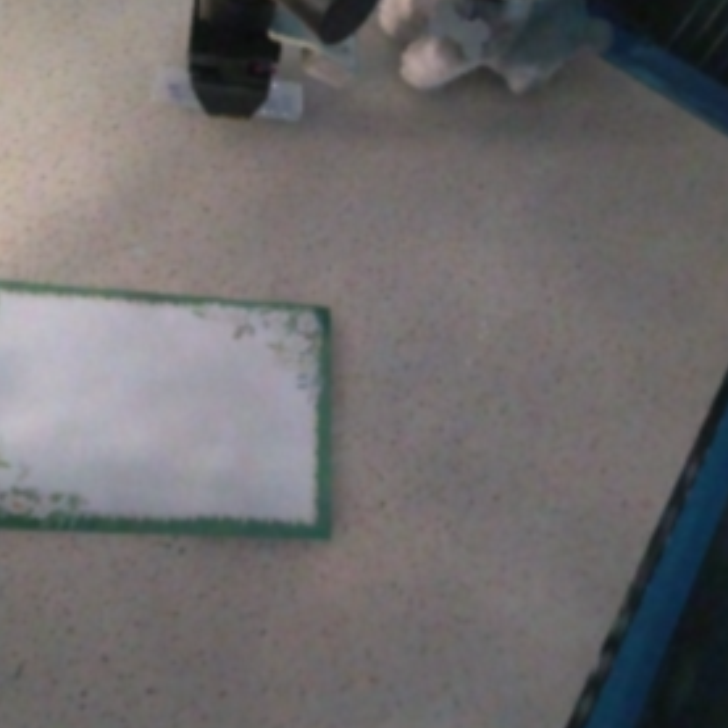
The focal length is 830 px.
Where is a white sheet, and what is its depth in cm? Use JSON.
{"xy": [56, 406], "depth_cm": 54.7}
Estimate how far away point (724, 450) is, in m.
0.628
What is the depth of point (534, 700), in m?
0.513
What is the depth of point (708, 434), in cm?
69.5
